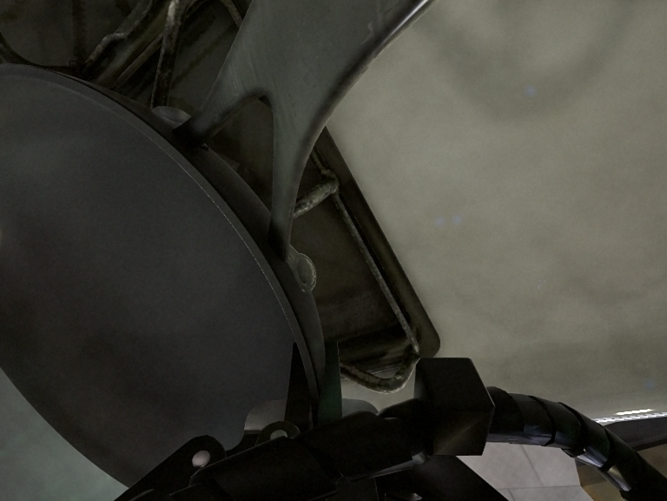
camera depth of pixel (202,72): 203 mm
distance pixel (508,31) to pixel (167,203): 152 mm
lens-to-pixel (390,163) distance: 167 mm
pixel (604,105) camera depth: 132 mm
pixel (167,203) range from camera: 169 mm
